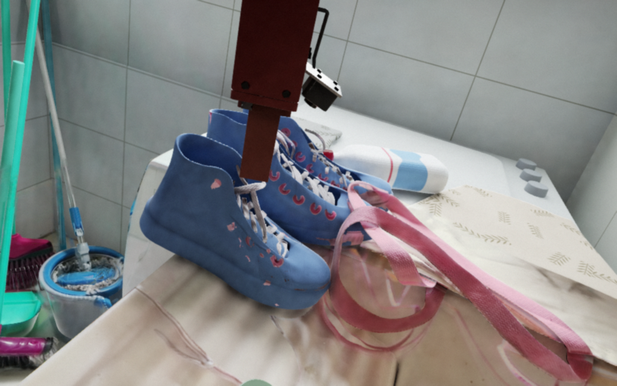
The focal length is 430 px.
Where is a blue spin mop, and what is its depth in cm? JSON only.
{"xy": [79, 277], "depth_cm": 132.3}
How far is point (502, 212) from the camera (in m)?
0.727
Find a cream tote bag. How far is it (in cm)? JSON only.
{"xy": [547, 277], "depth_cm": 56.0}
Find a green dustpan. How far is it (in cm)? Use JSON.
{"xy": [14, 117], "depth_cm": 99.4}
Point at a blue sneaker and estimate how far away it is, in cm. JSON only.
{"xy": [282, 269], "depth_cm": 44.0}
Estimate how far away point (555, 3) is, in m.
0.986
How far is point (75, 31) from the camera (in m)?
1.414
